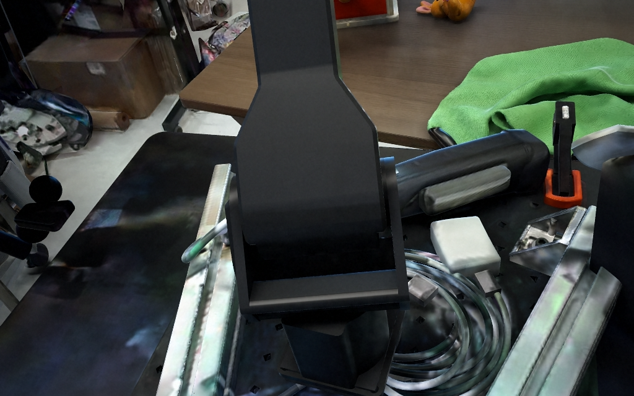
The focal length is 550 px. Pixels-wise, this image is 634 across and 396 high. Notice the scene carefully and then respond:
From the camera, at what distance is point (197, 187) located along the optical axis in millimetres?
566

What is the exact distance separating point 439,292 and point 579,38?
1.605ft

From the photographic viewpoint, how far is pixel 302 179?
25.9 cm

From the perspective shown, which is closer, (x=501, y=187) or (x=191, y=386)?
(x=191, y=386)

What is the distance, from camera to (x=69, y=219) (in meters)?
1.740

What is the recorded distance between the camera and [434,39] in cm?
76.4

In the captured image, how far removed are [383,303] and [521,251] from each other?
7.38 inches

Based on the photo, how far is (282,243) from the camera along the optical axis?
26.8cm

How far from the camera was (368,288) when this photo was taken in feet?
0.877

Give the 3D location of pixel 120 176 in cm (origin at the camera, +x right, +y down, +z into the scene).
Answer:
(-21.3, -2.4, 60.0)

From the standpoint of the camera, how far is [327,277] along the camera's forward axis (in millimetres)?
278

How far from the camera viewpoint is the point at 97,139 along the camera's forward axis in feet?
6.726

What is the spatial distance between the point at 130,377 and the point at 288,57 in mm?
287

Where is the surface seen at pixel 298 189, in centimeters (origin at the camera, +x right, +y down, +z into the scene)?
(-0.9, -0.4, 25.9)

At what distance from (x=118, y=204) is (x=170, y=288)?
0.455 feet

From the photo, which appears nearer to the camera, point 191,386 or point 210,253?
point 191,386
